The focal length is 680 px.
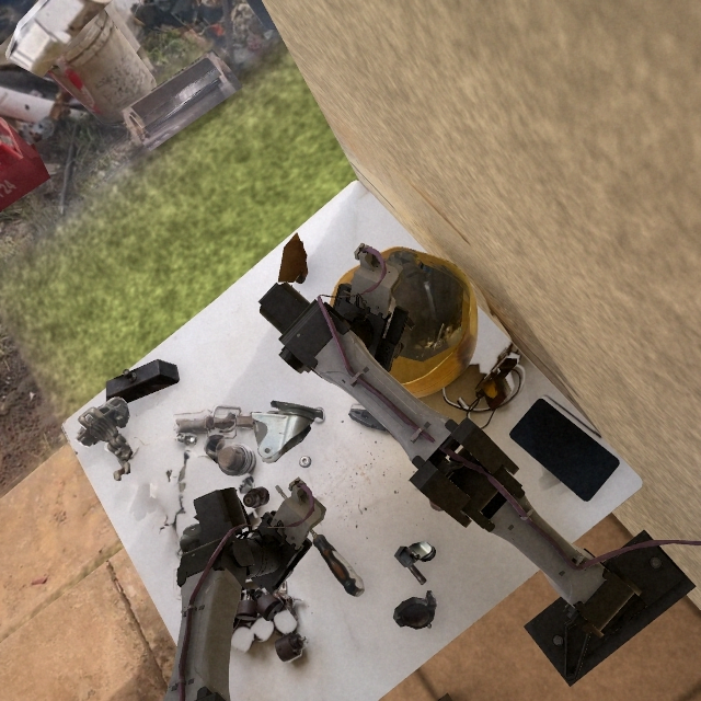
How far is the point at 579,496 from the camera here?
1.028 m

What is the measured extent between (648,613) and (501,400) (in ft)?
1.202

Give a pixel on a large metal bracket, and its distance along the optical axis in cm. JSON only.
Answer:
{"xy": [275, 431], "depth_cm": 112.3}

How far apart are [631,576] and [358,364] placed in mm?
530

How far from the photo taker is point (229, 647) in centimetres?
79.2

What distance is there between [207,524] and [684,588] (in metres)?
0.669

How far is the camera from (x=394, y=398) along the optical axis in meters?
0.745

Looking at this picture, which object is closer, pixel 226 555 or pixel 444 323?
pixel 226 555

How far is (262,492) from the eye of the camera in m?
1.158

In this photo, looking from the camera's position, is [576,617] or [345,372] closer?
[345,372]

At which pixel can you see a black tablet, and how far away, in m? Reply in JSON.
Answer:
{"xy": [541, 433], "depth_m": 1.071}

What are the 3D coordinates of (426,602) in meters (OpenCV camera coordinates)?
(0.116, 0.385, 1.039)

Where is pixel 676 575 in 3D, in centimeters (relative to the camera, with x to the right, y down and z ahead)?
(45.3, 31.3, 94.8)

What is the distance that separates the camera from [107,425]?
1.274 metres

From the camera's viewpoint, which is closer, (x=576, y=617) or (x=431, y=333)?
(x=576, y=617)

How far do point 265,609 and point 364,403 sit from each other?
50.8 cm

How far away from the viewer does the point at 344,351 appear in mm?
775

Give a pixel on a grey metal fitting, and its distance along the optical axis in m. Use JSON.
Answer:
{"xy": [104, 414], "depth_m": 1.276}

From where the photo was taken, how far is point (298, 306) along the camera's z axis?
87.1 cm

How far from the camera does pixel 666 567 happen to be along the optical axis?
95.5 centimetres

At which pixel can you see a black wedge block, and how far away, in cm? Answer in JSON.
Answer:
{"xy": [153, 380], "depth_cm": 127.4}
